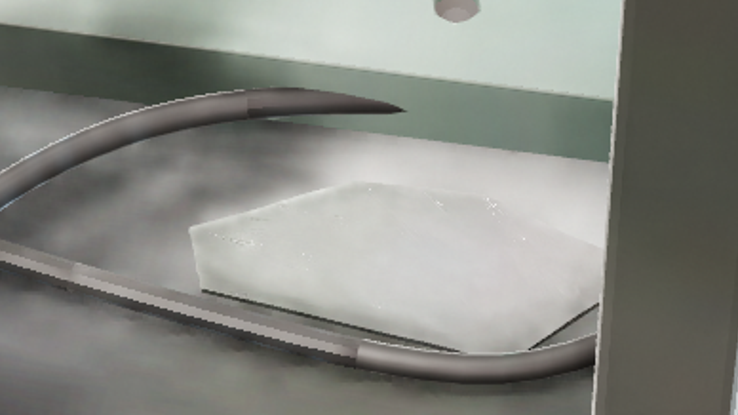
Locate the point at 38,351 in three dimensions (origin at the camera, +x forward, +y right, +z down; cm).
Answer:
(56.1, -4.1, 1.8)

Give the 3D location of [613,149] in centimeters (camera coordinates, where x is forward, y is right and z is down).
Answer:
(50.4, 2.7, -0.6)

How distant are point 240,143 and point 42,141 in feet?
0.083

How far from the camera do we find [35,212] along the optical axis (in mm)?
574

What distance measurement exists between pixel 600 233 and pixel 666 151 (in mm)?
72

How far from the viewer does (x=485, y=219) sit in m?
0.572

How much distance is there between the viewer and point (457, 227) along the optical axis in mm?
572

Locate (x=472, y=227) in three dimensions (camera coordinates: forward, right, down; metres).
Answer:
(0.572, 0.013, 0.003)

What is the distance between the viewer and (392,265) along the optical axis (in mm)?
568

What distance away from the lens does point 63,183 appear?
57.7cm

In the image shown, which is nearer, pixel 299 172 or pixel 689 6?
pixel 689 6

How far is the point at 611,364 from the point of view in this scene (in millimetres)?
534

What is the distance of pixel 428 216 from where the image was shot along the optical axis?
1.879 ft

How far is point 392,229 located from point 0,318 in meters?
0.050

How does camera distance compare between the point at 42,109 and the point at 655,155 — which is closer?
the point at 655,155

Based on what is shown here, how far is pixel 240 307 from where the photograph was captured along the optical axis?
0.565m

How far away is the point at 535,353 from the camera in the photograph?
55.5 centimetres

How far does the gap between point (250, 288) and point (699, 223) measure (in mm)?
76

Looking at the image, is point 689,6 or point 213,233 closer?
point 689,6
